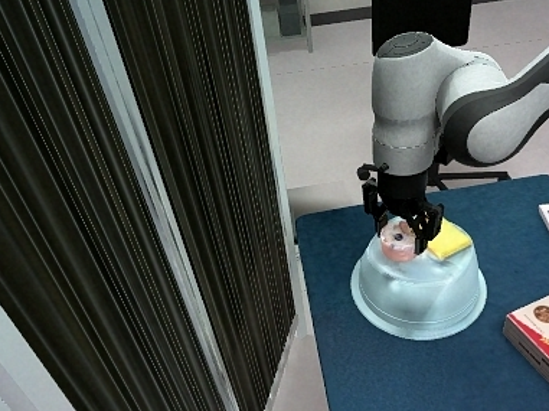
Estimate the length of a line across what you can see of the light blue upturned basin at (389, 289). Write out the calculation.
Actual size ≈ 24.9 cm
Opposite edges: (350, 283), (486, 293)
Size in pixels = √((486 - 350)² + (293 - 283)²) = 136 px
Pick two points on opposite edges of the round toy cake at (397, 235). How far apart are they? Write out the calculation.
Actual size ≈ 7.2 cm
Opposite edges: (396, 220), (400, 262)
Size in pixels = √((400 - 396)² + (262 - 220)²) = 42 px
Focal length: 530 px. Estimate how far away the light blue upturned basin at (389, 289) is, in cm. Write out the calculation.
Depth = focal length × actual size / size in pixels = 530 × 24.9 / 136 = 97.0 cm
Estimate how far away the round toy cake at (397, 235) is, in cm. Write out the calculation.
Depth = focal length × actual size / size in pixels = 530 × 7.2 / 42 = 90.9 cm
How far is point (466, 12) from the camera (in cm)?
206.3
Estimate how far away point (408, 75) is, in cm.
65.1
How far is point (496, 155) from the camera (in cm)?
62.2
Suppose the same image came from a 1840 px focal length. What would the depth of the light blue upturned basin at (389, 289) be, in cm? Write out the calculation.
Depth = focal length × actual size / size in pixels = 1840 × 24.9 / 136 = 336.9 cm
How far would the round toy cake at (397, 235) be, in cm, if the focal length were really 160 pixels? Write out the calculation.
Depth = focal length × actual size / size in pixels = 160 × 7.2 / 42 = 27.4 cm
